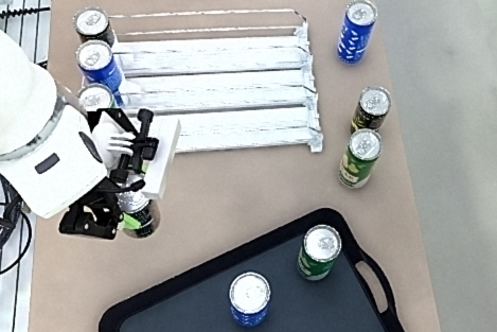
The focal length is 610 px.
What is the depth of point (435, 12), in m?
2.365
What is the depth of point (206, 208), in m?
0.977
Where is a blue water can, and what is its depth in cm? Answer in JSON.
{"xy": [365, 16], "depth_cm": 102.6}
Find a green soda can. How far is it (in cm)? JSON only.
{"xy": [309, 264], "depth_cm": 86.2}
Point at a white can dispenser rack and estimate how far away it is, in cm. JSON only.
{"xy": [232, 95], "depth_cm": 106.0}
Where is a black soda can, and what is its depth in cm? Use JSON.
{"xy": [370, 105], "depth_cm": 97.3}
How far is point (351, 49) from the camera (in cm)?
108.2
